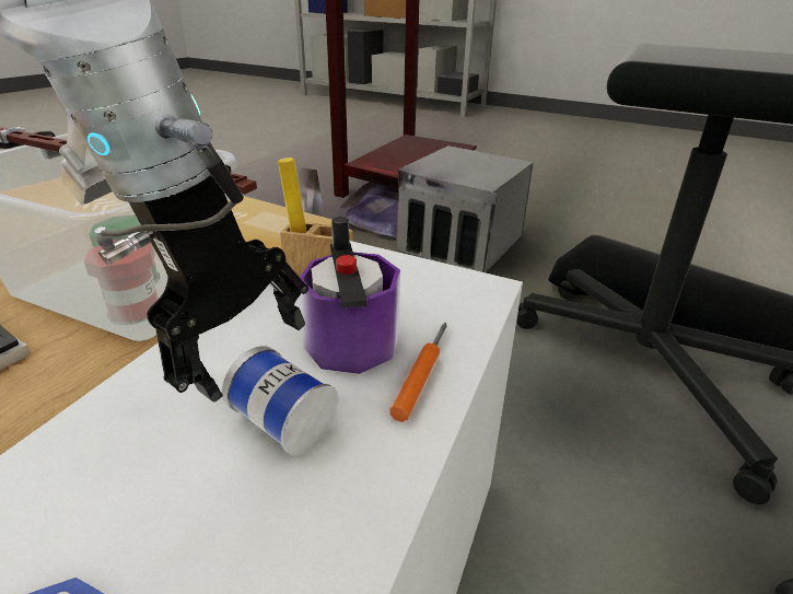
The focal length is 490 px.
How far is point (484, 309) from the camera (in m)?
0.53
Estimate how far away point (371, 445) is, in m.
0.37
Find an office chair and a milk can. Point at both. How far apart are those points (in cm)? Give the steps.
Office chair: at (634, 79), depth ≈ 66.2 cm
Milk can: at (258, 370), depth ≈ 36.1 cm
Offset in the image plane ≈ 52.4 cm
Depth offset = 66.2 − 36.1 = 30.1 cm
Distance = √(offset in the image plane² + depth offset²) = √(52.4² + 30.1²) = 60.4 cm
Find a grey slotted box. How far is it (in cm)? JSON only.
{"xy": [470, 245], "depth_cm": 130.5}
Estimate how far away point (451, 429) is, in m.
0.38
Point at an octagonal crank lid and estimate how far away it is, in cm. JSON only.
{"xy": [352, 289], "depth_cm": 40.6}
